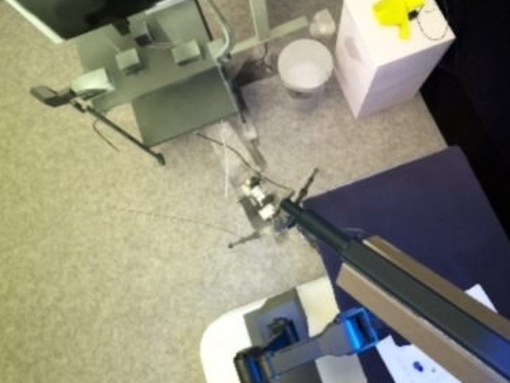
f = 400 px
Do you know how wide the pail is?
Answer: 0.25 metres
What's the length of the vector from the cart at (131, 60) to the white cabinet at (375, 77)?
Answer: 1.05 metres
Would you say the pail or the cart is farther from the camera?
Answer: the pail
